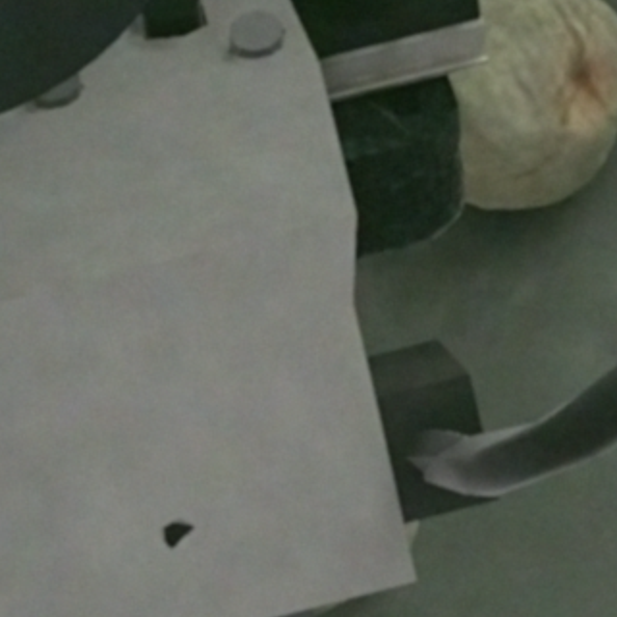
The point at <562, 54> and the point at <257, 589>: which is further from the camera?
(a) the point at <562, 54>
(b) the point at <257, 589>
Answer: a
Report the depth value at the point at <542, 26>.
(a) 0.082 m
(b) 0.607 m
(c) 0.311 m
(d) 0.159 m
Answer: b
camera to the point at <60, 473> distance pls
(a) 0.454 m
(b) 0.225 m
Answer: a
